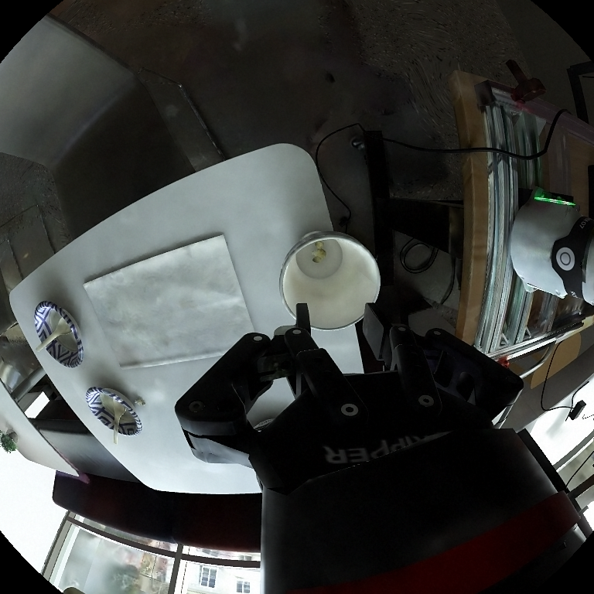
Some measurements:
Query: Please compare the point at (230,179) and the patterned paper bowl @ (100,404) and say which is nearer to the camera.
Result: point at (230,179)
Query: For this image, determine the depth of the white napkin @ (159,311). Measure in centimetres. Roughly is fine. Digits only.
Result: 37
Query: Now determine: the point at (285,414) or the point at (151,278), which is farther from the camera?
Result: point at (151,278)
